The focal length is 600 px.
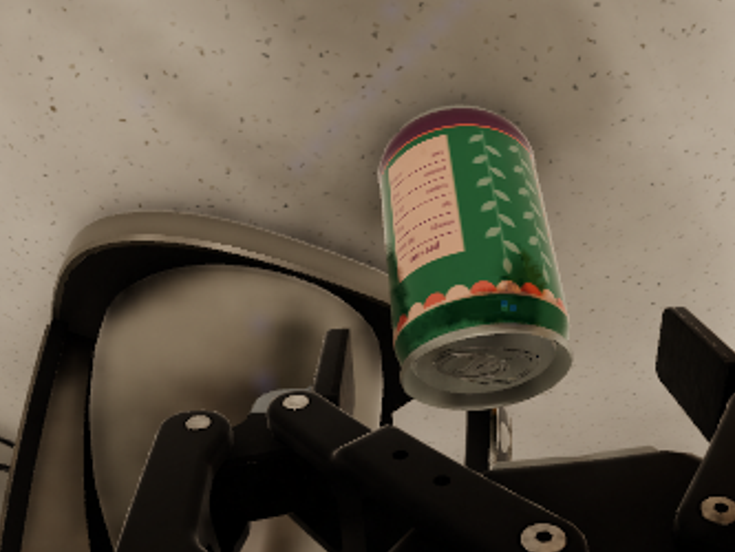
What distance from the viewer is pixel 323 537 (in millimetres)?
108

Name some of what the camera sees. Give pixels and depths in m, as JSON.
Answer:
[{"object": "green can", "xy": [455, 266], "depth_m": 0.163}]

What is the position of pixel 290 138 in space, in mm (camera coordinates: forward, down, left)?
(217, -50, 29)

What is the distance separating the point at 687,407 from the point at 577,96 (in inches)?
4.63

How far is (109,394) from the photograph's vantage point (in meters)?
0.22

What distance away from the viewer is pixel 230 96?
0.657 feet

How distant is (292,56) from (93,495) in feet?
0.92

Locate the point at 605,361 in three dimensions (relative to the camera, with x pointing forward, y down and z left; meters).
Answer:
(0.368, 0.057, -0.153)

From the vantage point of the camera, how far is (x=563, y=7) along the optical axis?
171 mm

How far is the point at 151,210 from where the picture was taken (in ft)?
0.80

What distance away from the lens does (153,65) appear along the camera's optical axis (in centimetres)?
18.8

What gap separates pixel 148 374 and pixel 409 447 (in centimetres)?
15.4

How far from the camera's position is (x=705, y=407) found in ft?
0.42

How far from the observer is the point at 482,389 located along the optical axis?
18.7cm

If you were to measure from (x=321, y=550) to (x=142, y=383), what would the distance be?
0.09m

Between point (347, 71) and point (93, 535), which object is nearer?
point (347, 71)
